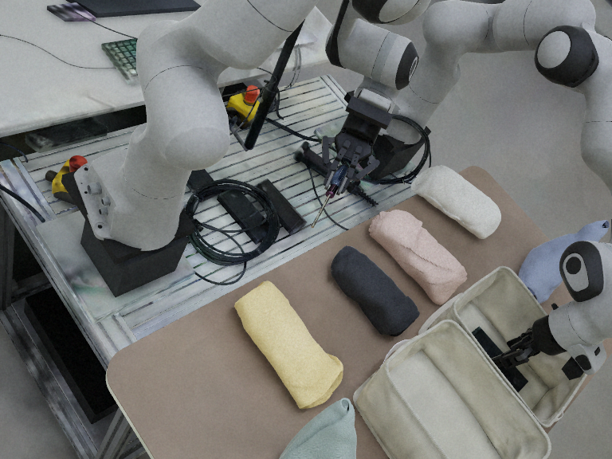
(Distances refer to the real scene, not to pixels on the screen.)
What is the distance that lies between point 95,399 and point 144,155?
0.927m

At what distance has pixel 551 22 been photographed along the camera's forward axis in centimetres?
115.8

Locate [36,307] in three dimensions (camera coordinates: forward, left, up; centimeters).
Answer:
(165.9, 75.2, -21.6)

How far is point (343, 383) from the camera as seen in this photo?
3.696 feet

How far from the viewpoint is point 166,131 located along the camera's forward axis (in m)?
0.811

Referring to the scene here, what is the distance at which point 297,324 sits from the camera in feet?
3.538

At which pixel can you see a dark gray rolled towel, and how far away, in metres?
(386,306), 1.189 metres

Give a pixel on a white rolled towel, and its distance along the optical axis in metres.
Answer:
(476, 217), 1.463 metres

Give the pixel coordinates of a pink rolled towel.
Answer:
(433,260)

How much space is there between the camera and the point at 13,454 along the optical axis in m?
1.639

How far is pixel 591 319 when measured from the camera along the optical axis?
1.044 metres

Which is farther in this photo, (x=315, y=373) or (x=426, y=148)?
(x=426, y=148)

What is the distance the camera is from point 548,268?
4.768 ft

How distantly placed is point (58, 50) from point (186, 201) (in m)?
0.478

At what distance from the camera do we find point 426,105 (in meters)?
1.510

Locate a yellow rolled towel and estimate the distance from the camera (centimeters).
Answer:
(301, 360), 103.6 centimeters

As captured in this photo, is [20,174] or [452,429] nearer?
[452,429]

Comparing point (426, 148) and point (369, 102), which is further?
point (426, 148)

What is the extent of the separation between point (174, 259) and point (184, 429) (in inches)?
14.46

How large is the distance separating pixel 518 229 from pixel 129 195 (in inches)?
41.79

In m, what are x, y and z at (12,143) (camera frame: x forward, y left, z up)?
(1.632, 0.805, 0.237)
